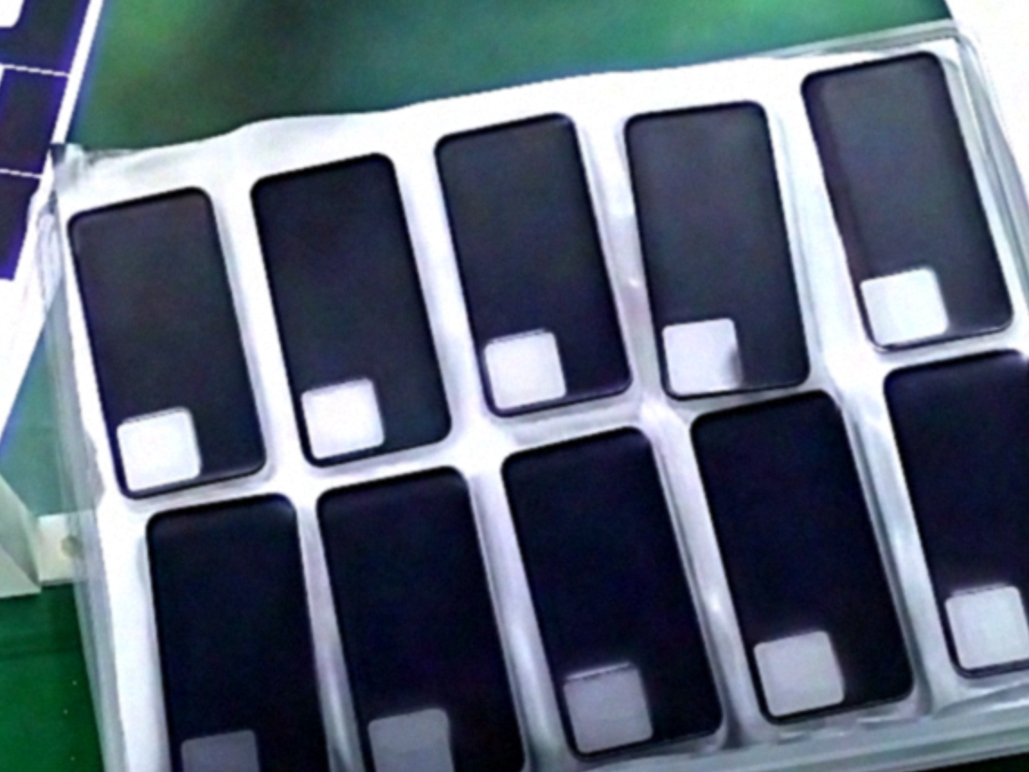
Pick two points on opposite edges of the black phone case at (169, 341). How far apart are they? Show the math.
True size: about 8.1 cm
Edge pixels: (91, 358), (239, 327)
Apparent size = sqrt((239 - 91)^2 + (358 - 327)^2) = 151 px
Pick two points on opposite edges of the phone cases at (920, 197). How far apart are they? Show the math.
True size: about 8.0 cm
Edge pixels: (835, 220), (976, 183)
Apparent size = sqrt((976 - 835)^2 + (220 - 183)^2) = 146 px
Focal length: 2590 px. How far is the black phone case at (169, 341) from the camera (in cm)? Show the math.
Distance = focal length * true size / apparent size = 2590 * 8.1 / 151 = 138.9 cm
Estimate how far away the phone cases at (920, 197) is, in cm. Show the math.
Distance = focal length * true size / apparent size = 2590 * 8.0 / 146 = 141.9 cm
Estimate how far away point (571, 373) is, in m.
1.376
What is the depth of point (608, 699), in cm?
132.6
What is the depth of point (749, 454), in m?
1.365
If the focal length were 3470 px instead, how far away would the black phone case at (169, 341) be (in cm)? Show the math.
Distance = focal length * true size / apparent size = 3470 * 8.1 / 151 = 186.1 cm
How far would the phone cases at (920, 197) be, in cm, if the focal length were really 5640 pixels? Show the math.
Distance = focal length * true size / apparent size = 5640 * 8.0 / 146 = 309.0 cm
